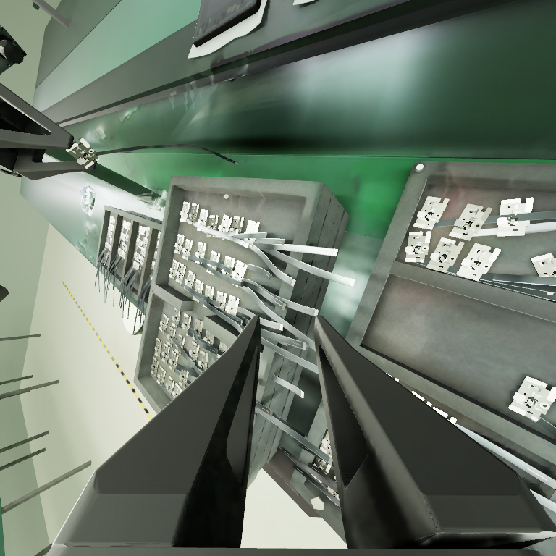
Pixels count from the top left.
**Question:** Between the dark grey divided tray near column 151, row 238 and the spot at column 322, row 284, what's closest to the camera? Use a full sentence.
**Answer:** Of the dark grey divided tray near column 151, row 238 and the spot at column 322, row 284, nearest the camera position is the spot at column 322, row 284.

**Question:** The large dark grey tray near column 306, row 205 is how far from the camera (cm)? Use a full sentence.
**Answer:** In camera coordinates, the large dark grey tray near column 306, row 205 has a depth of 21.2 centimeters.

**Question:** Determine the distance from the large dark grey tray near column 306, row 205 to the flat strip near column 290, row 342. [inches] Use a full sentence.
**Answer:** The straight-line distance between the large dark grey tray near column 306, row 205 and the flat strip near column 290, row 342 is 5.8 inches.

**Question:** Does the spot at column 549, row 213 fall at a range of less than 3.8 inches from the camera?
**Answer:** no

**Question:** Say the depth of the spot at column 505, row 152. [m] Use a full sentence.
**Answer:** The spot at column 505, row 152 appears at a camera distance of 0.214 meters.

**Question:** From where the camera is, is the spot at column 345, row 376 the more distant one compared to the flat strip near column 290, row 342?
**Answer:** no

